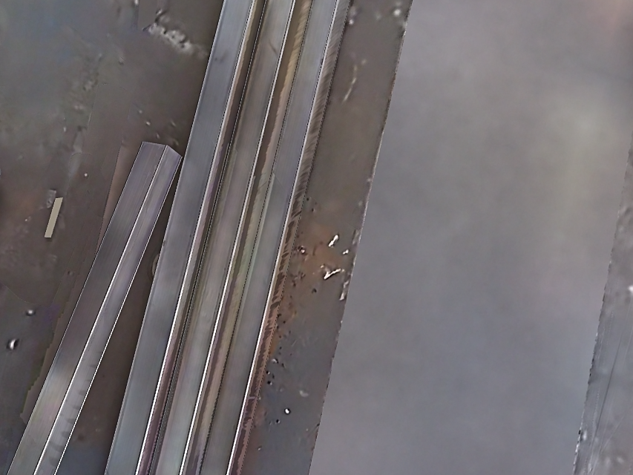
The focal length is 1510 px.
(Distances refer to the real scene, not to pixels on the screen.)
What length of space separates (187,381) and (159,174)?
0.262 metres

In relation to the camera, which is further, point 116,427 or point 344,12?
point 344,12

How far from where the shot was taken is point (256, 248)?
1899mm

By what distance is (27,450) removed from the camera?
1.806 m

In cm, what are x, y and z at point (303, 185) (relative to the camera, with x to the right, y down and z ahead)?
(-1.6, -6.6, 192.3)

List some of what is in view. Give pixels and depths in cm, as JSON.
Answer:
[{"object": "long grey metal strip", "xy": [155, 159], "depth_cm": 189.1}, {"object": "steel angle strip", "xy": [249, 335], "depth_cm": 186.4}]

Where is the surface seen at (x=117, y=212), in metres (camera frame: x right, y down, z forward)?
(-0.249, -0.031, 1.886)

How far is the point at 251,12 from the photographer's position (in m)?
1.945

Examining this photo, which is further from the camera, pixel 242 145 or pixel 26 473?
pixel 242 145

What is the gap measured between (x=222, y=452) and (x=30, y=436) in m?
0.231

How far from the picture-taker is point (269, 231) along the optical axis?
1.899 metres

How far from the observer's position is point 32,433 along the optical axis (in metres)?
1.812

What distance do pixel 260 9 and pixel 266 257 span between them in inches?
13.11

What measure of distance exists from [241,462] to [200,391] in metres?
0.103

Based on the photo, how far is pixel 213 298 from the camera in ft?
6.110

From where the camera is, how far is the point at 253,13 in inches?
76.75

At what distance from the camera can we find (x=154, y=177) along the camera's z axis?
6.168 feet
